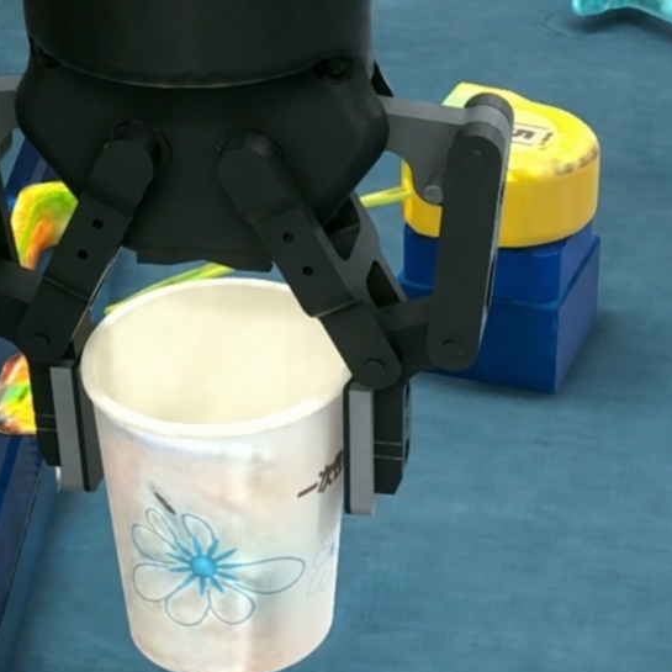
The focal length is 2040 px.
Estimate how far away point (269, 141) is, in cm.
44.5
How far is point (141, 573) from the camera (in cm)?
49.6
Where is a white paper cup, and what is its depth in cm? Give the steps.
Position in the image: (236, 518)
Opposite edges: (198, 280), (273, 671)
Size in the image = sqrt((273 - 198)^2 + (671 - 280)^2) = 398 px
Real size: about 10.1 cm
Distance = focal length * real size / size in the image = 2040 * 10.1 / 398 = 51.8 cm
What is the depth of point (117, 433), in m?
0.472
